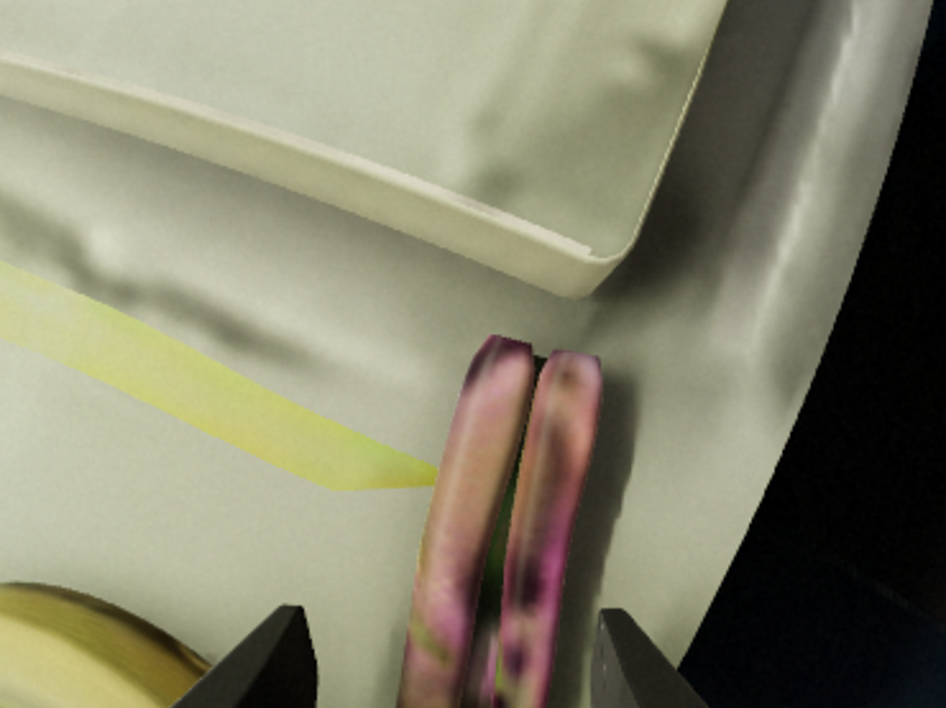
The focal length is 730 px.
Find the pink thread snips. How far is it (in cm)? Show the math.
Location: (494, 578)
Edges: (406, 634), (554, 660)
Size in pixels = sqrt((554 - 406)^2 + (660 - 634)^2) = 150 px
Actual size ≈ 2.1 cm
Distance from the camera = focal length * actual size / size in pixels = 730 * 2.1 / 150 = 10.2 cm
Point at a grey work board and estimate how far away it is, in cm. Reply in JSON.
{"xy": [484, 169], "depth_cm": 7.3}
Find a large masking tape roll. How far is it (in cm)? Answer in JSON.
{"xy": [8, 660], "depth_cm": 8.7}
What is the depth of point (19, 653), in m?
0.087
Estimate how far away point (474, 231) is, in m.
0.082
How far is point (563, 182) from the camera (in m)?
0.073
